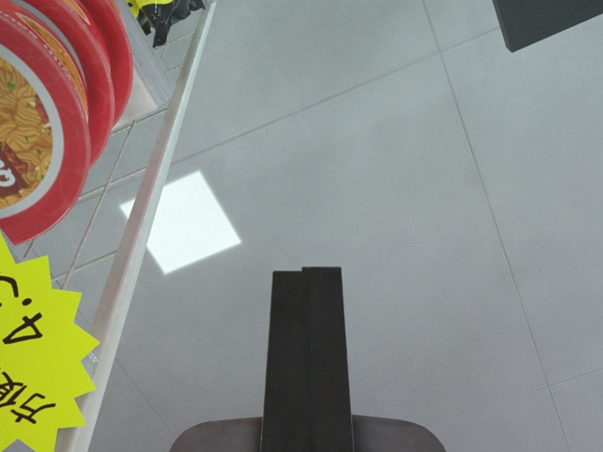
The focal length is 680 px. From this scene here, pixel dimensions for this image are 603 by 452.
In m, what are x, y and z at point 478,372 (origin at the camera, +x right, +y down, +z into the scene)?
(0.379, 0.315, 1.464)

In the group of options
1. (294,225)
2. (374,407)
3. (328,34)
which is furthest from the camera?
(374,407)

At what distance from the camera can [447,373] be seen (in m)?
1.46

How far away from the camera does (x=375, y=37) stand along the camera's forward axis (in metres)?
1.09

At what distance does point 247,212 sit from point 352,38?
36.1 centimetres

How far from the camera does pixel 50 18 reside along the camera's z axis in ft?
1.43

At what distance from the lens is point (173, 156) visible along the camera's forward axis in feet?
3.87

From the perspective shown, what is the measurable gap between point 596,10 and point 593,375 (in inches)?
49.27

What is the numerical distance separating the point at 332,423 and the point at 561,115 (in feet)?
3.90

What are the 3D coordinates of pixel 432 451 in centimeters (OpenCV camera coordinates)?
(1.7, 2.9, 8.7)

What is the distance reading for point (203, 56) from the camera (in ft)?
3.58

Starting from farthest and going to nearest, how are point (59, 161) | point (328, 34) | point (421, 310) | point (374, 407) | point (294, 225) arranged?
1. point (374, 407)
2. point (421, 310)
3. point (294, 225)
4. point (328, 34)
5. point (59, 161)

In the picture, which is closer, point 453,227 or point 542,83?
point 542,83

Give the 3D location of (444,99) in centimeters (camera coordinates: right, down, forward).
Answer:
(24.1, -21.3, 114.5)

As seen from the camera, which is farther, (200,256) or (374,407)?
(374,407)

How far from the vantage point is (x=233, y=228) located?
1.26 meters

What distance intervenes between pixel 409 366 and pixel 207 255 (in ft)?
1.64

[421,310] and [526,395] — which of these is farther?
[526,395]

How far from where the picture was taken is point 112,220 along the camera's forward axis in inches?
48.78

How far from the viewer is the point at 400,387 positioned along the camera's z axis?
4.845 feet

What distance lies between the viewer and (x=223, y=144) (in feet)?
3.84

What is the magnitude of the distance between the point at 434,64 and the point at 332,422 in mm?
1087

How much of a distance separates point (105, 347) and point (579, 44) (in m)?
1.00
